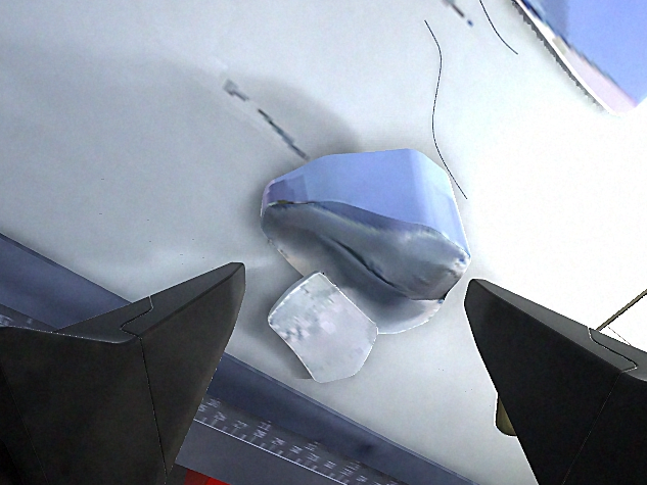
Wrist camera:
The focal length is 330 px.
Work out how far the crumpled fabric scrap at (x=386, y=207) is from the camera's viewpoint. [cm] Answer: 8.6 centimeters
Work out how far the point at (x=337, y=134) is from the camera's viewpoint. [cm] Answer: 10.0 centimeters
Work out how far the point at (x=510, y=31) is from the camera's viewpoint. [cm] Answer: 9.1 centimeters
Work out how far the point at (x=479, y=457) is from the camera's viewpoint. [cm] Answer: 16.3 centimeters
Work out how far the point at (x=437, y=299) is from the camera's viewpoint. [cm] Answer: 11.0 centimeters
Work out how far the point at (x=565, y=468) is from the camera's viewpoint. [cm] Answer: 6.6 centimeters
